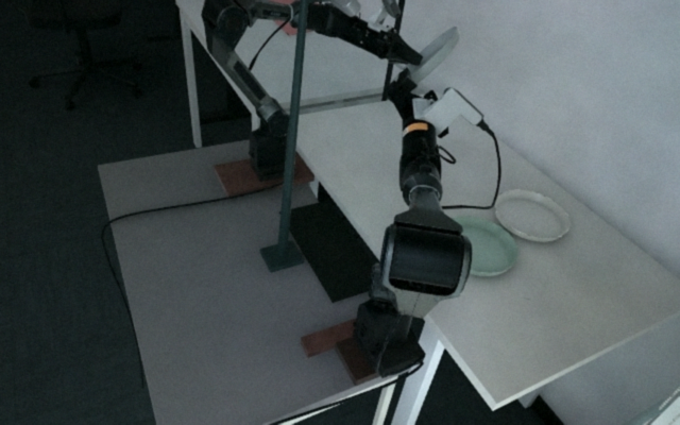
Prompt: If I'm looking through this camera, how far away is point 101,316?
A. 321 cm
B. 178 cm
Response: B

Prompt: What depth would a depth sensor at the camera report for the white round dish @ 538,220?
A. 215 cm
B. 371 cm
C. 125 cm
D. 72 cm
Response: C

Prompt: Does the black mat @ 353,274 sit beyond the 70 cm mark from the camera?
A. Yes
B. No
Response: A

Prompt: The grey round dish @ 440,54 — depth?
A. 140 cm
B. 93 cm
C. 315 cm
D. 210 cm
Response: B

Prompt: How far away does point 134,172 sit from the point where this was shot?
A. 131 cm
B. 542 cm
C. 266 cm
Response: A

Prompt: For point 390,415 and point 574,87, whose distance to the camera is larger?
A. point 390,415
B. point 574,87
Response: A

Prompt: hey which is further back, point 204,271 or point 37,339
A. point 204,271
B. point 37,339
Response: B

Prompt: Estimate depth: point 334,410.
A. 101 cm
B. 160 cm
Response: B

